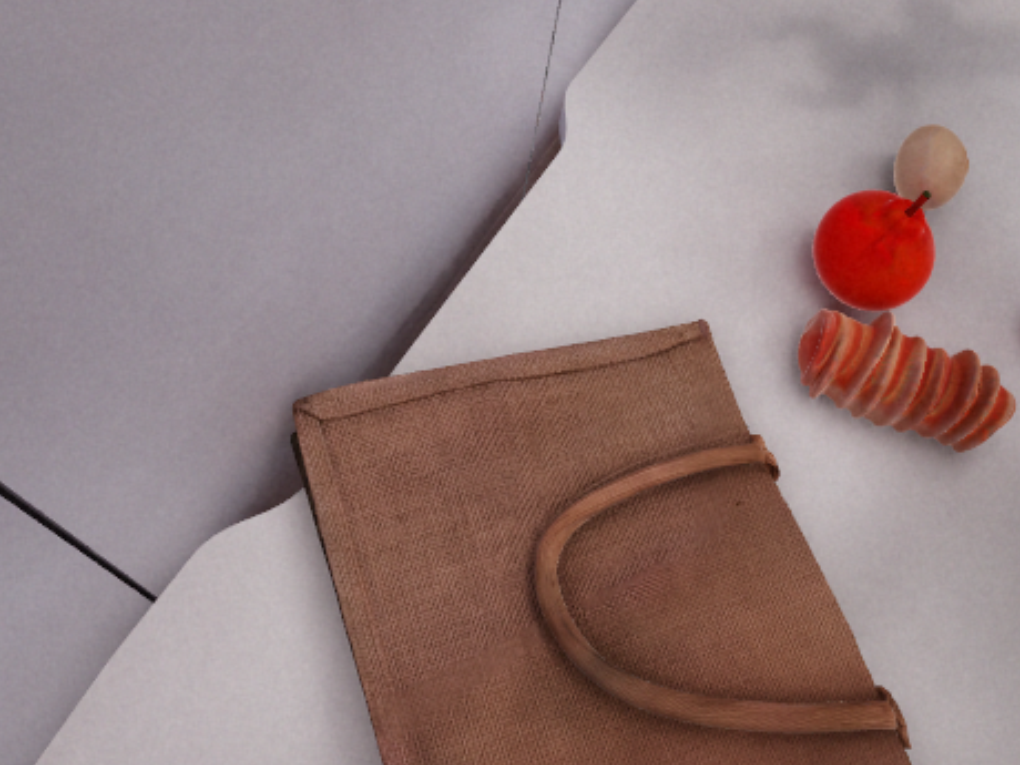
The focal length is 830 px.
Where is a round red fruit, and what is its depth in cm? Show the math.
Location: (854, 238)
Opposite edges: (812, 250), (935, 250)
Size in pixels = 935 - 812 = 123 px
Physical size ≈ 7.9 cm
Depth = focal length × physical size / size in pixels = 830 × 7.9 / 123 = 53.3 cm
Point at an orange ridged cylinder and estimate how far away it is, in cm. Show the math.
Location: (892, 378)
Opposite edges: (802, 331), (1002, 426)
Size in pixels = √((1002 - 802)² + (426 - 331)²) = 221 px
Physical size ≈ 13.8 cm
Depth = focal length × physical size / size in pixels = 830 × 13.8 / 221 = 51.8 cm
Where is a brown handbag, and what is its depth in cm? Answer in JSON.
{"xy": [699, 679], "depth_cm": 43.9}
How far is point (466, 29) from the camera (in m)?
0.40
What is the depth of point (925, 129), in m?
0.61
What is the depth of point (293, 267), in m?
0.36
